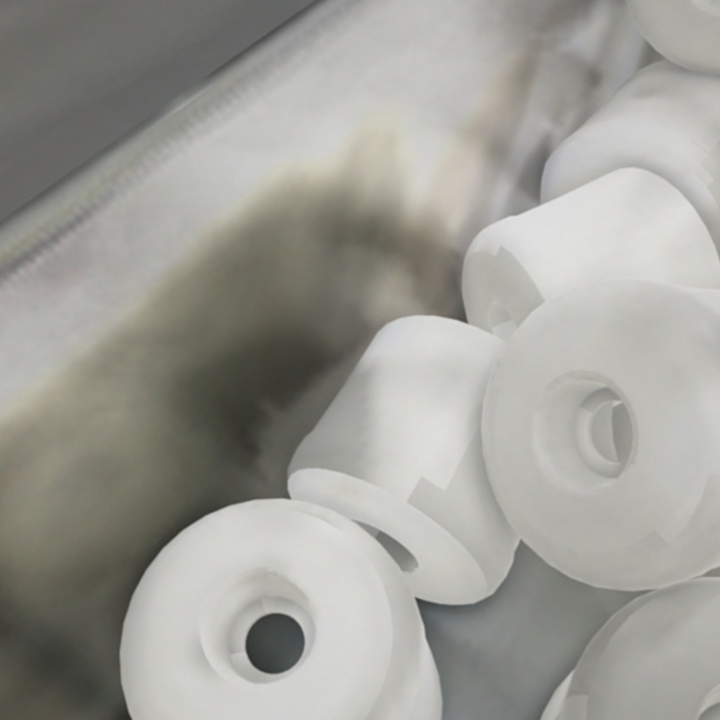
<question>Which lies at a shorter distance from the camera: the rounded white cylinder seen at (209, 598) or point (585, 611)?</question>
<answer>The rounded white cylinder seen at (209, 598).</answer>
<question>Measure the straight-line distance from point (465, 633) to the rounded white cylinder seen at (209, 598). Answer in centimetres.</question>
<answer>~7.3 cm.</answer>
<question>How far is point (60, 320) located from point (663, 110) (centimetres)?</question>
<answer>~18.3 cm.</answer>
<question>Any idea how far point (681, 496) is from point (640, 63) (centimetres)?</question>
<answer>~20.6 cm.</answer>
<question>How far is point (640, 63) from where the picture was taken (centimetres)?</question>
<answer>~27.1 cm.</answer>
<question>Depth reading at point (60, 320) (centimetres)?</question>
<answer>~12.2 cm.</answer>
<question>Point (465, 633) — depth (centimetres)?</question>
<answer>~18.9 cm.</answer>
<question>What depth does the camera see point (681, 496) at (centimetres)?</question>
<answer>~12.0 cm.</answer>
